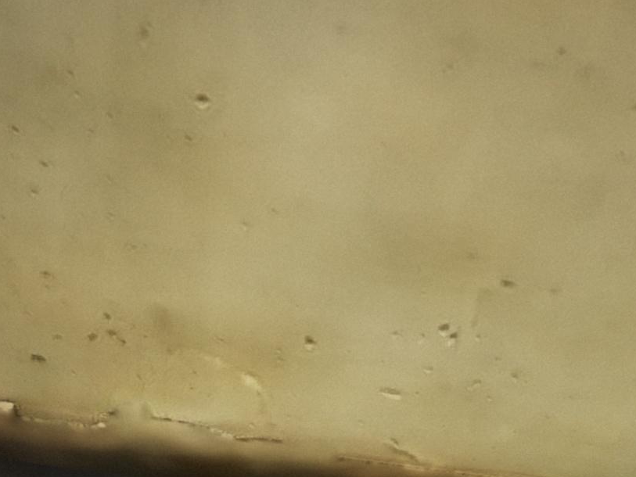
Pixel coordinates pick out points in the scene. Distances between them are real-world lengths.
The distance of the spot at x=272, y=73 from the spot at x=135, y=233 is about 13.8cm.
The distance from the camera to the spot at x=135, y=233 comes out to 31.3cm.
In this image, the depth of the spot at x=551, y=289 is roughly 33.1cm.
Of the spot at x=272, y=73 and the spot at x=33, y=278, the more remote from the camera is the spot at x=33, y=278.
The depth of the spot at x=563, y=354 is 35.4cm.
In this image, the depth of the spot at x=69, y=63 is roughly 26.7cm.
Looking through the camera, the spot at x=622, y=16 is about 25.9cm away.
